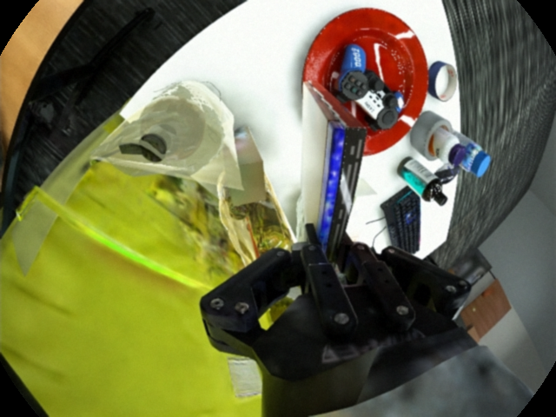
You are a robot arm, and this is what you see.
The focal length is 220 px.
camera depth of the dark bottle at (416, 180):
393 mm
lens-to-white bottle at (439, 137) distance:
339 mm
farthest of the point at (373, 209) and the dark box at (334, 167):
the point at (373, 209)
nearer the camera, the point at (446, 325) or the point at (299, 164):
the point at (446, 325)
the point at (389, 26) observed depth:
219 mm
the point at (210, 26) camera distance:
197 mm
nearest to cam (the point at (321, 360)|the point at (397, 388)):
the point at (397, 388)
